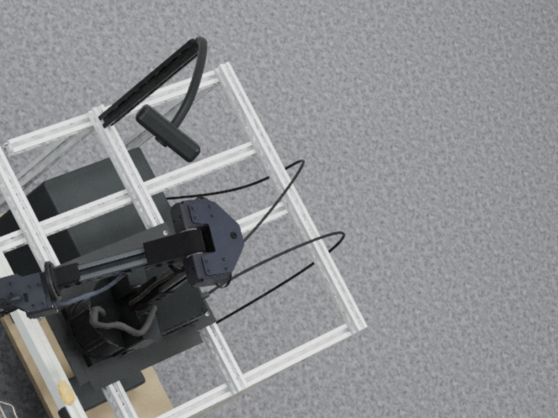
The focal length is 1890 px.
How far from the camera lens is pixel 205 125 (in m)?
3.636

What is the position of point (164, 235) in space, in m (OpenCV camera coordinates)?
(-0.164, 0.039, 2.711)

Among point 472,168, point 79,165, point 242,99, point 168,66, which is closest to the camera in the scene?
point 168,66

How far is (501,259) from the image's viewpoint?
12.966 feet

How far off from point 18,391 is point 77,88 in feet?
2.026

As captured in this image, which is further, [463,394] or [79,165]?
[463,394]

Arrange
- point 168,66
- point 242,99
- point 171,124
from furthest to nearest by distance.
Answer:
point 242,99 > point 168,66 > point 171,124

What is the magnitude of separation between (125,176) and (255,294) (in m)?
0.870

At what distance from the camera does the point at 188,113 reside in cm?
362.4

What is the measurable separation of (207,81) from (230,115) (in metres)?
0.782

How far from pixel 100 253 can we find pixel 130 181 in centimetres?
13.5

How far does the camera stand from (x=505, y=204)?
158.30 inches

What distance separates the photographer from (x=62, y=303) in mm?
2301

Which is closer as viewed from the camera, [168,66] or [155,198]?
[168,66]

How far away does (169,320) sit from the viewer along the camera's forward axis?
2586mm

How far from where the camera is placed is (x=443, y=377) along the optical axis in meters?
3.738

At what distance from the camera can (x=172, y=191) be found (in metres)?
3.530

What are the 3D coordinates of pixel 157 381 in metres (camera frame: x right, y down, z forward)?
(-0.208, 0.296, 3.244)

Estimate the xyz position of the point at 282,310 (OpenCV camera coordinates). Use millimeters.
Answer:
(6, 193, 3571)

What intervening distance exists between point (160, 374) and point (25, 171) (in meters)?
0.598

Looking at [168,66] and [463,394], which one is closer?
[168,66]

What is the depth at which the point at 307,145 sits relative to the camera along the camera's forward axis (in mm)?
3765

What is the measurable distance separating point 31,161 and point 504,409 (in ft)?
3.621
